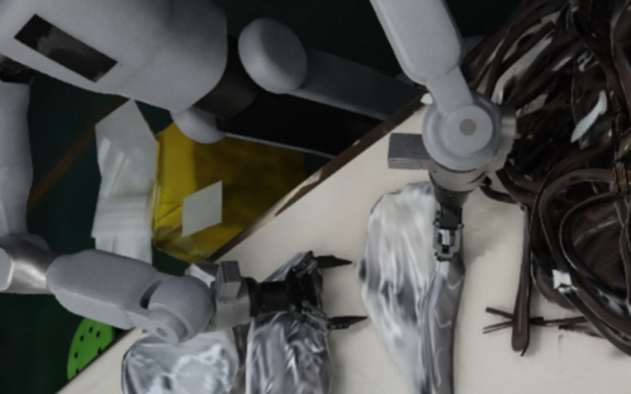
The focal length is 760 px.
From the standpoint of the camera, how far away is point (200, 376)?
1.45 metres

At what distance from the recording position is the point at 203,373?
56.80 inches

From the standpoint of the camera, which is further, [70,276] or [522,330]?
[70,276]

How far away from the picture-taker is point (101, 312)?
1.19 m

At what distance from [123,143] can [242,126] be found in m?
1.07

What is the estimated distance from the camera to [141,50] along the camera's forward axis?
1.20 meters

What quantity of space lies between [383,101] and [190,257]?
1.00m

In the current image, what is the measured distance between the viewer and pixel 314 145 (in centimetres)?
162.7

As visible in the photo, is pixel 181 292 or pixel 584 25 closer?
pixel 584 25

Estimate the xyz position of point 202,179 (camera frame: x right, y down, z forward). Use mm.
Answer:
(-331, -52, 2211)

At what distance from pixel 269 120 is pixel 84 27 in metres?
0.43

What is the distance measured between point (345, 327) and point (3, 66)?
2.374 feet

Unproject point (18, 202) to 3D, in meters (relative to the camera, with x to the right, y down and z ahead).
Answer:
(-0.521, 0.009, 1.328)

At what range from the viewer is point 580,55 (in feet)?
3.13

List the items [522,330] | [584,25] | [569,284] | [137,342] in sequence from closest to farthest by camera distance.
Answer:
[584,25]
[569,284]
[522,330]
[137,342]

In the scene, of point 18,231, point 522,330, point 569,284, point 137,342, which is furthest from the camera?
point 137,342

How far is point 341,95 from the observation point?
1.49 m

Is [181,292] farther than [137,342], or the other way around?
[137,342]

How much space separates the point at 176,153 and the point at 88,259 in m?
1.07

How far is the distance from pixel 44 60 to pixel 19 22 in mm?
83

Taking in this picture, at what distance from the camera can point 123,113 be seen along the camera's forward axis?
2.49 m

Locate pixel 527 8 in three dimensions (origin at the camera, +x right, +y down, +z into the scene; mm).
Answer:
(307, -273, 1087)

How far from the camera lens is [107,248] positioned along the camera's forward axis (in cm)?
232.3
